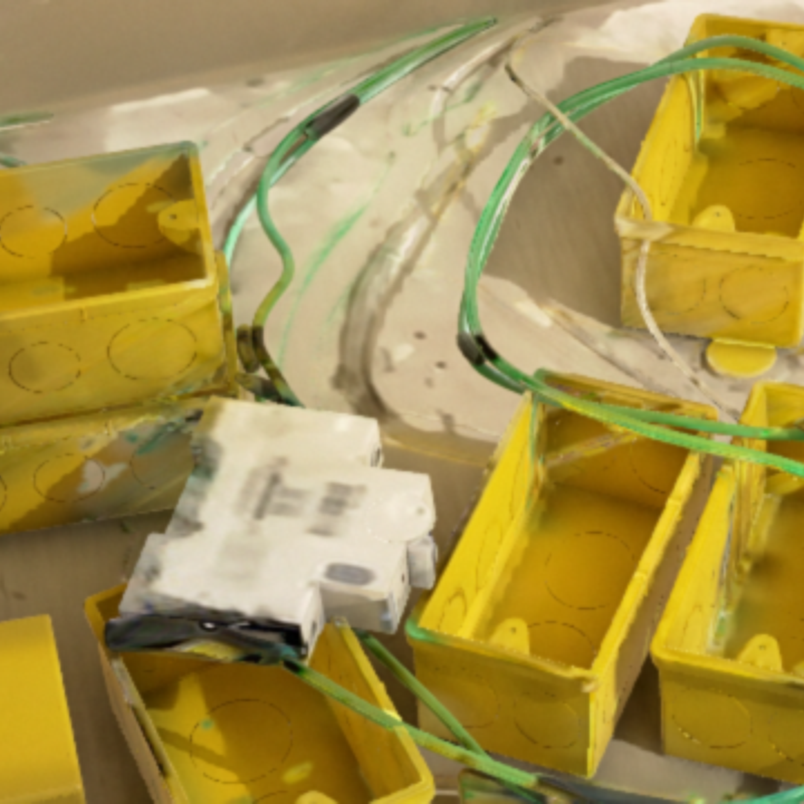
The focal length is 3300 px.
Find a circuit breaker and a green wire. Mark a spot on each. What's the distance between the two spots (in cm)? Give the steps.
Circuit breaker: pixel (246, 561), depth ≈ 87.0 cm
Green wire: pixel (380, 655), depth ≈ 87.6 cm
Offset in the image plane ≈ 4.3 cm
Depth offset = 87.6 - 87.0 = 0.6 cm
Straight-line distance = √(offset in the image plane² + depth offset²) = √(4.3² + 0.6²) = 4.3 cm
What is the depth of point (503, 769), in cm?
84.8
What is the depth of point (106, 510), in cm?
95.8
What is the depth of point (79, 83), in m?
1.090
